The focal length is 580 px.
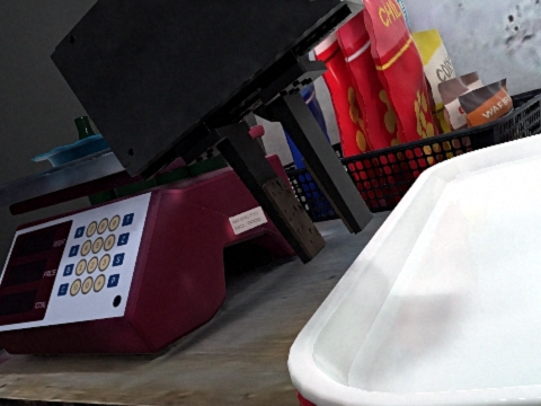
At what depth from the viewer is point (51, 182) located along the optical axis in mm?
601

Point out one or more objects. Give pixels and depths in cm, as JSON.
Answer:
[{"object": "dark red weighing scale", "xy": [121, 282], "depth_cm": 52.1}, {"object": "red packet", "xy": [388, 49], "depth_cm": 77.9}]

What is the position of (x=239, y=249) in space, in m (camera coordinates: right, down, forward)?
(-0.039, 0.058, 0.724)

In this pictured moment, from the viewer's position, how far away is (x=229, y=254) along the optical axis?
2.428 feet

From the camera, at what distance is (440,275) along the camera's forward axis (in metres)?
0.30

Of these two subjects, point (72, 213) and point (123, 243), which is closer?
point (123, 243)

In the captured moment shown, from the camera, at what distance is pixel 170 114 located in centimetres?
30.0

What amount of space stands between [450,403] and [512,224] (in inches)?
8.93

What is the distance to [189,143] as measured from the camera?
303 millimetres

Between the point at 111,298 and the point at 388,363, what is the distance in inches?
13.78

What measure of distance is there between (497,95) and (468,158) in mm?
336

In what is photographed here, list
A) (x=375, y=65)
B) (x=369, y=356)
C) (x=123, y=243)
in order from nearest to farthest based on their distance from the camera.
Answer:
(x=369, y=356) < (x=123, y=243) < (x=375, y=65)

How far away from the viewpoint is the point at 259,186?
0.30 m

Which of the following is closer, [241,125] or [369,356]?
[369,356]

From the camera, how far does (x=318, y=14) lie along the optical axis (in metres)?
0.26

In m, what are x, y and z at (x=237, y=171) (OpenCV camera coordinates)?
(-0.017, -0.016, 0.303)

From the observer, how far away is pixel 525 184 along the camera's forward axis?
1.452 ft

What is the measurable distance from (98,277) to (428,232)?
314 millimetres
